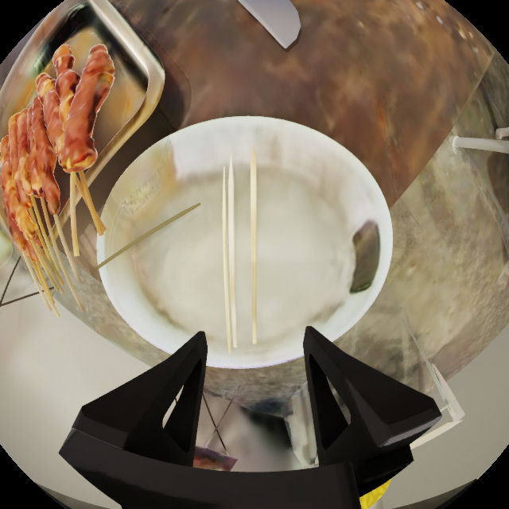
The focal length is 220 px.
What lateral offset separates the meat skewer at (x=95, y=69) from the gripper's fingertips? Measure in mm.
135 mm to the left
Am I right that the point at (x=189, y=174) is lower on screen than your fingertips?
no
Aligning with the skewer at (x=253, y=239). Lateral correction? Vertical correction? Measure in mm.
1 mm to the left, 23 mm up
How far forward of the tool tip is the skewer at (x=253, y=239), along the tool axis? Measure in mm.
90 mm
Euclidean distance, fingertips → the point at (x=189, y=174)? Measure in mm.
132 mm
